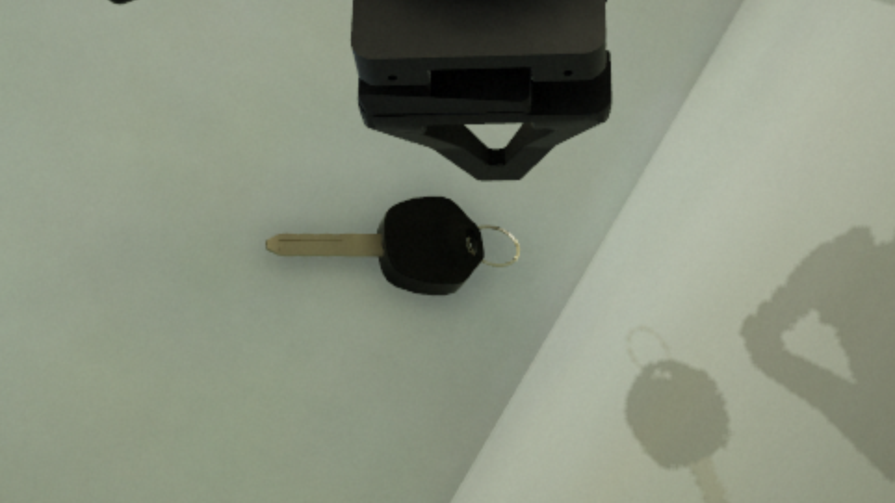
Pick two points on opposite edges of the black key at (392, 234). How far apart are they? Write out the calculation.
Actual size: about 2.7 cm
Edges: (392, 206), (392, 285)
Apparent size = 285 - 206 = 79 px
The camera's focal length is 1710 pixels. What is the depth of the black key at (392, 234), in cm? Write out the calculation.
Depth = focal length * actual size / apparent size = 1710 * 2.7 / 79 = 58.4 cm
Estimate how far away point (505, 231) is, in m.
0.608
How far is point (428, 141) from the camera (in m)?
0.486
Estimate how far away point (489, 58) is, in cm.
43.2
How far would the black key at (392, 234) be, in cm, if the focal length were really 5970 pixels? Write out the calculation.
Depth = focal length * actual size / apparent size = 5970 * 2.7 / 79 = 204.0 cm
